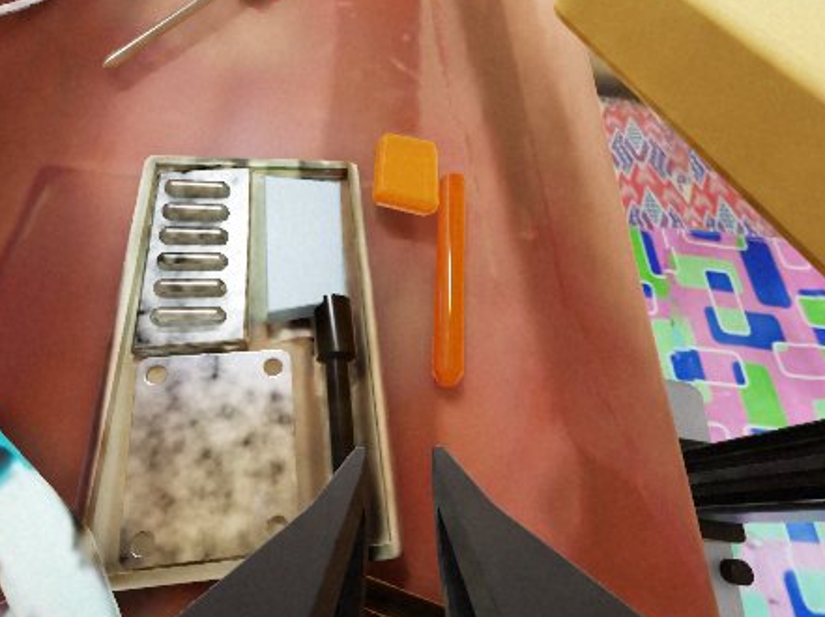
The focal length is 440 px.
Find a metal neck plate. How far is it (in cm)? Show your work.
Pixel: (182, 427)
Edge pixels: (200, 355), (209, 558)
Size in the image = sqrt((209 - 200)^2 + (558 - 355)^2) = 203 px
True size: about 6.3 cm
Distance = focal length * true size / size in the image = 440 * 6.3 / 203 = 13.7 cm
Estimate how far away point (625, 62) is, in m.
0.07
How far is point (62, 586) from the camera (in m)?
0.11
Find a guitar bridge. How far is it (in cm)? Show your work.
Pixel: (208, 307)
Edge pixels: (146, 259), (250, 262)
Size in the image = sqrt((250 - 146)^2 + (262 - 259)^2) = 104 px
True size: about 3.7 cm
Distance = focal length * true size / size in the image = 440 * 3.7 / 104 = 15.7 cm
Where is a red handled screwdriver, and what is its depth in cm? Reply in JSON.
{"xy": [189, 8], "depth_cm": 22.0}
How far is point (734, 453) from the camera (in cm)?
61.8
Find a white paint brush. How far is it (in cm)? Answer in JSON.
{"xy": [66, 616], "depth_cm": 11.0}
